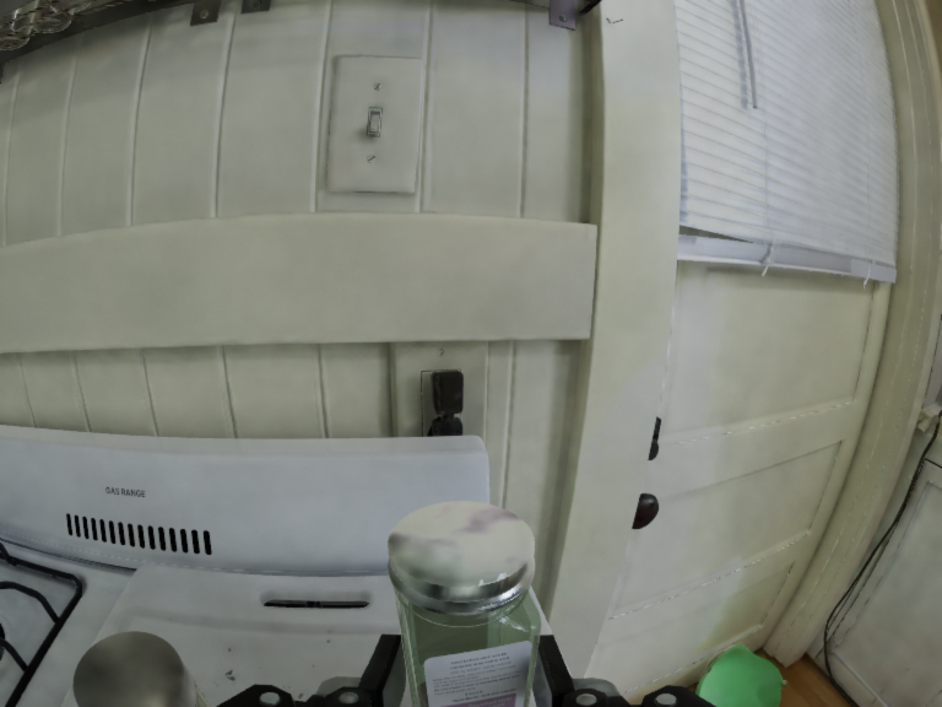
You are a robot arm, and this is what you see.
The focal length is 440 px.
[INFO] measured fingertip distance to the burner grate seen at [74, 600] (metres): 0.347
